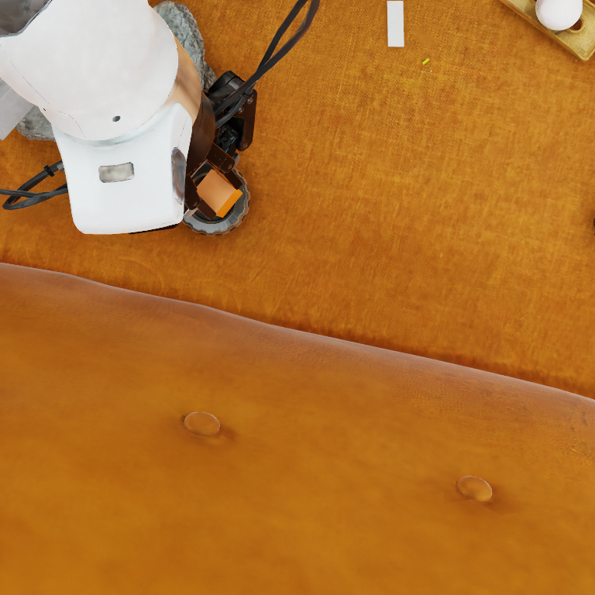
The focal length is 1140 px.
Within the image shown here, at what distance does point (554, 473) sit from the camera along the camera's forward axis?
2.454 ft

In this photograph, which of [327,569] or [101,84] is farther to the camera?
[327,569]

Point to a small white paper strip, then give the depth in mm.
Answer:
[398, 38], 928 mm

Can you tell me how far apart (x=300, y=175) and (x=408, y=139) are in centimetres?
9.3

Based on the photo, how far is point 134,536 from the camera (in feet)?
2.05

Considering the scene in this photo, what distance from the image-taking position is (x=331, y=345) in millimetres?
856

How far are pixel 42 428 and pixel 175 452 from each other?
80 millimetres

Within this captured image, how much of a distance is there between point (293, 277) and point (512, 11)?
283 millimetres

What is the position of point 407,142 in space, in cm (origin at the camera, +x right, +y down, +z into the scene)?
(9.0, -12.7, 93.4)

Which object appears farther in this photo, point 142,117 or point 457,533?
point 457,533

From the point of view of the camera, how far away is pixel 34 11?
0.53m

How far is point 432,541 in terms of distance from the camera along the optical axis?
679 mm

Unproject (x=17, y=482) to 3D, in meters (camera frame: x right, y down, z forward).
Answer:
(-0.155, 0.103, 0.631)

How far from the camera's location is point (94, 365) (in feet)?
2.44

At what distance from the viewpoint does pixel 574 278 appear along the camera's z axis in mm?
941

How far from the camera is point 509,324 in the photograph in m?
0.95

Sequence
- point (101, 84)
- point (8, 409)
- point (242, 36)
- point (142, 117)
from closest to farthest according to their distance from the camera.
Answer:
point (101, 84) < point (142, 117) < point (8, 409) < point (242, 36)

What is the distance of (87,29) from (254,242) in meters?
0.40
